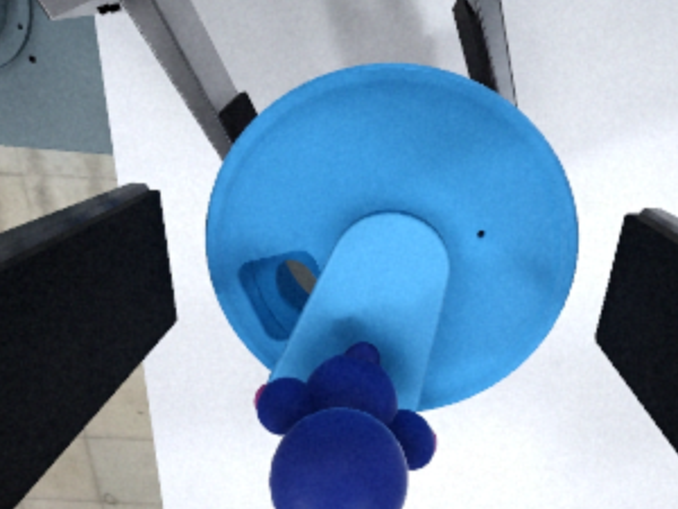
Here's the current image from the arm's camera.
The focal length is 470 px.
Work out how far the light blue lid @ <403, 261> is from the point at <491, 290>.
The distance is about 2.1 centimetres.

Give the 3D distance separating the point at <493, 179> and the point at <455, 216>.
1.0 centimetres or so.

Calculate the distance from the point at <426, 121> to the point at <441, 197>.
Somewhere around 1.5 centimetres.

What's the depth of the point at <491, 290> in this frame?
Its depth is about 9.8 centimetres.

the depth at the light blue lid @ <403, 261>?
The depth is 9.4 centimetres.

